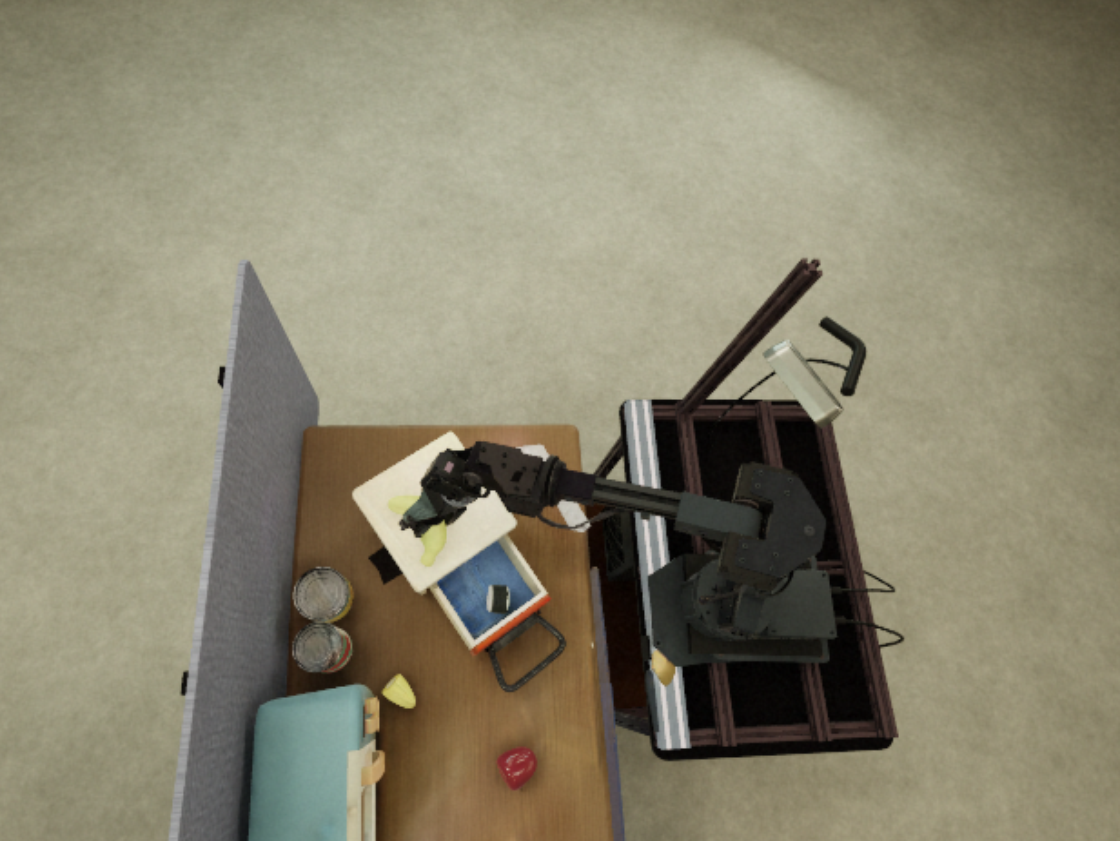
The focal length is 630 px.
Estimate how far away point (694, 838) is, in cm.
137.2
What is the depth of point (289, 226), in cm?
178.4
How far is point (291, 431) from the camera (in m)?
0.852
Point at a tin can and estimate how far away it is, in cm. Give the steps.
Location: (336, 593)
Edges: (294, 594), (353, 594)
Apparent size = 353 - 294 = 59 px
Actual size ~ 7.1 cm
Depth = focal length * actual size / apparent size = 630 * 7.1 / 59 = 75.8 cm
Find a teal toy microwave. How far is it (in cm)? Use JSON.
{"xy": [294, 772], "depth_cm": 62.9}
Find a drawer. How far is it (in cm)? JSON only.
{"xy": [514, 625], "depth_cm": 75.7}
